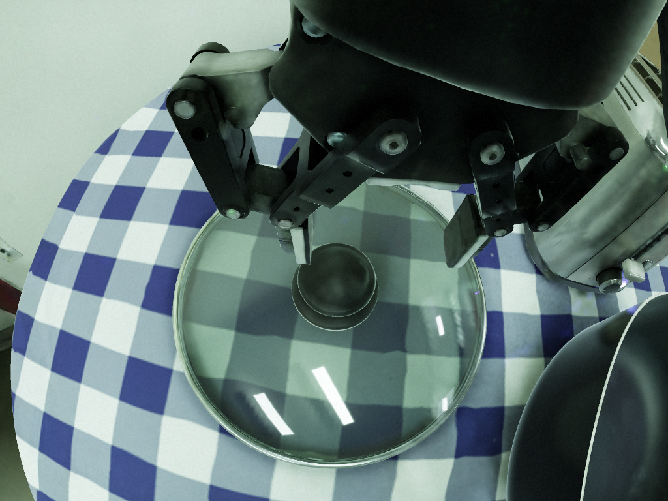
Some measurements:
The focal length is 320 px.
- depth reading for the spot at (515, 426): 0.204 meters
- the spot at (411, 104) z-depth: 0.069 meters
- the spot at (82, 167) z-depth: 0.292 meters
